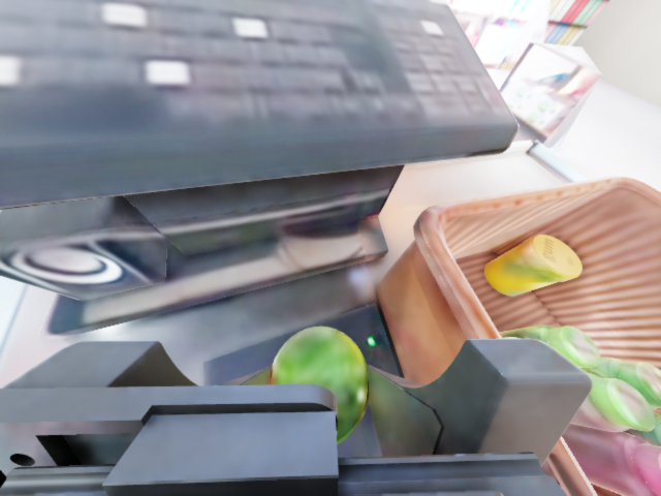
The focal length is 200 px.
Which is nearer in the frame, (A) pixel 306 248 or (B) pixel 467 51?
(B) pixel 467 51

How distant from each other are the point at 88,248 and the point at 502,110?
1.121ft

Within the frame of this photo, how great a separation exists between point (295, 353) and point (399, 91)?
7.17 inches

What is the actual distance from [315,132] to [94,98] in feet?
0.299

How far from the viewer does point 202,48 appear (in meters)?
0.101

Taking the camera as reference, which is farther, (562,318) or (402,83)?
(562,318)

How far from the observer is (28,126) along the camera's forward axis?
7.3 cm

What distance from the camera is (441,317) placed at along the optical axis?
0.146m

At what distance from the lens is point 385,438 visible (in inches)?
3.86

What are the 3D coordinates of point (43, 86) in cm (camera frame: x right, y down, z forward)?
(-11.4, -6.4, 7.8)

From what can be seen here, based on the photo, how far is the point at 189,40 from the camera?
10.1cm

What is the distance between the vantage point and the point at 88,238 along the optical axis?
166 millimetres

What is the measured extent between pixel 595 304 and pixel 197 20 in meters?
0.496

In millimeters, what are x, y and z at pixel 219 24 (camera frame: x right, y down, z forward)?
(-61, -123, 109)

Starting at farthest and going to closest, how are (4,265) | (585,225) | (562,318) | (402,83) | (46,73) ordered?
(562,318) > (585,225) > (4,265) > (402,83) > (46,73)

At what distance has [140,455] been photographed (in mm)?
27

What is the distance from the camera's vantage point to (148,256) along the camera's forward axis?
21.9cm

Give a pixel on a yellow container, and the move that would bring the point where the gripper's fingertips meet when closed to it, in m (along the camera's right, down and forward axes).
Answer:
(503, 270), offset (0.270, -0.054, 0.157)
